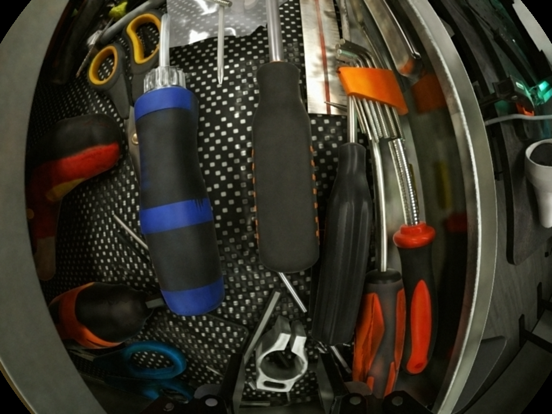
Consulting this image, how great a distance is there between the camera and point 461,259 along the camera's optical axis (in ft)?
0.296

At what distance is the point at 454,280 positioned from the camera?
0.312 ft

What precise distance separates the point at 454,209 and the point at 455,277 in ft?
0.132

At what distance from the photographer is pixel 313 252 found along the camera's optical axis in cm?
9.3

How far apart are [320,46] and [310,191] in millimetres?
98

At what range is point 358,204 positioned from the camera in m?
0.093

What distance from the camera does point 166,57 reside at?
0.096 meters

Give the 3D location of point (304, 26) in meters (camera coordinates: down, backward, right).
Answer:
(-0.117, -0.109, 0.018)

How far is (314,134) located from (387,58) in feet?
0.288

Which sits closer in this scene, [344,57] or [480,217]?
[480,217]

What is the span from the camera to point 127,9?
0.102 m

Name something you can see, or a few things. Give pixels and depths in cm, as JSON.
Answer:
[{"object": "red black screwdriver", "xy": [423, 299], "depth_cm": 9.9}, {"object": "dark grey screwdriver", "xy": [280, 143], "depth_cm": 8.9}, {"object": "silver round clamp", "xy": [293, 370], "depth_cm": 11.3}]

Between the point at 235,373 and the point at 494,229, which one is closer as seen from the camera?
the point at 494,229

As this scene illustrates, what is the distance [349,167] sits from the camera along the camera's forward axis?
0.318ft

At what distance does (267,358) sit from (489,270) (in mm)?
140

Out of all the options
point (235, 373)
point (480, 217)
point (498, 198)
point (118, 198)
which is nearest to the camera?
point (480, 217)

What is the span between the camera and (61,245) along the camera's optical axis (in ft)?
0.394

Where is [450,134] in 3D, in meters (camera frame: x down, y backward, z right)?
(-0.038, -0.086, 0.092)
